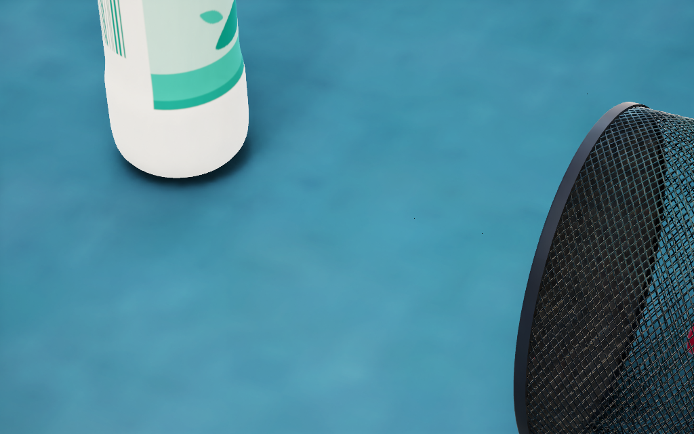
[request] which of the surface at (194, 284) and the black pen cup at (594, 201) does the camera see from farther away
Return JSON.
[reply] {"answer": "surface at (194, 284)"}
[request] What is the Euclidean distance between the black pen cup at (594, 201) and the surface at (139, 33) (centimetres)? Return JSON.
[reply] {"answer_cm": 15.1}
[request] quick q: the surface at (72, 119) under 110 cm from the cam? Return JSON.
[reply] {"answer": true}
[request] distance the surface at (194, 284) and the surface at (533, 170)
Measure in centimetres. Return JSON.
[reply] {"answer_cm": 9.8}
